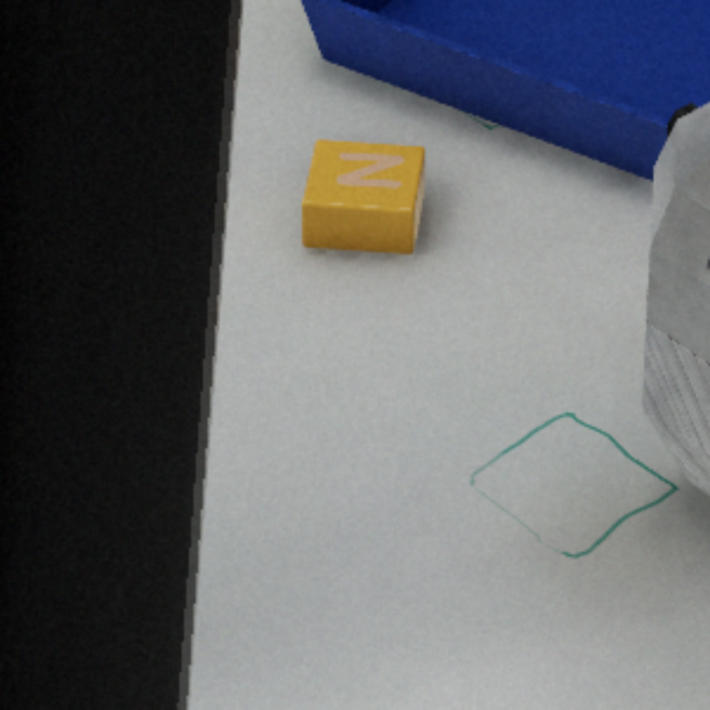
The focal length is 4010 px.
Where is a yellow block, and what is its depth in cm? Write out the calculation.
Position in the image: (388, 201)
Opposite edges: (304, 193), (421, 200)
Apparent span = √((421 − 304)² + (200 − 193)²) = 117 px
Actual span ≈ 3.1 cm
Depth = focal length × actual span / apparent span = 4010 × 3.1 / 117 = 106.2 cm
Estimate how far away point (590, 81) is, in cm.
112.7
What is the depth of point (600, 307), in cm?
104.8
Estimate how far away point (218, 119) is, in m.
0.41
